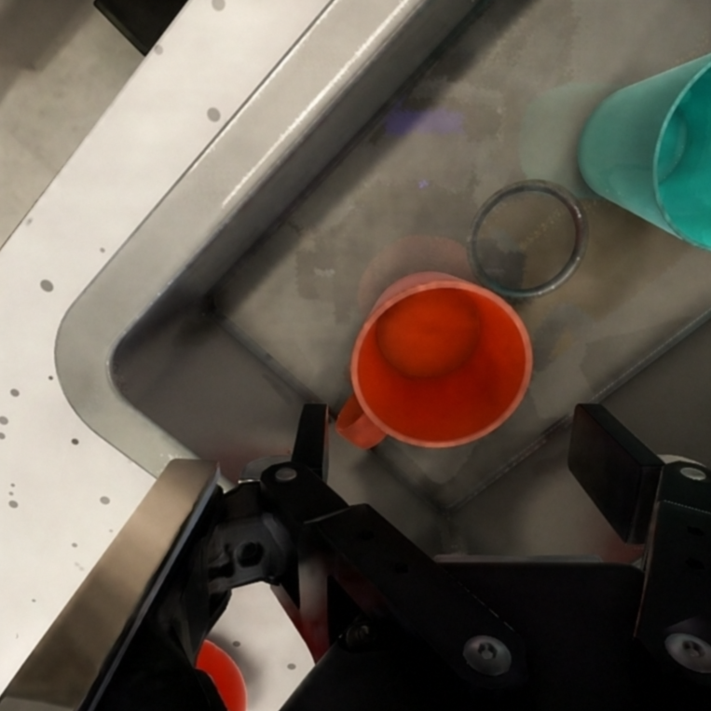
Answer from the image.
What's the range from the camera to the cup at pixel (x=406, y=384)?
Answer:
21 cm
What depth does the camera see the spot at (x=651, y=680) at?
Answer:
7 cm
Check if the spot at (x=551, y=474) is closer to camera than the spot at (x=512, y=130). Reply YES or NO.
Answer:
NO
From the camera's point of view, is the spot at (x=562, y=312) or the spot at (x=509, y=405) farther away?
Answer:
The spot at (x=562, y=312)
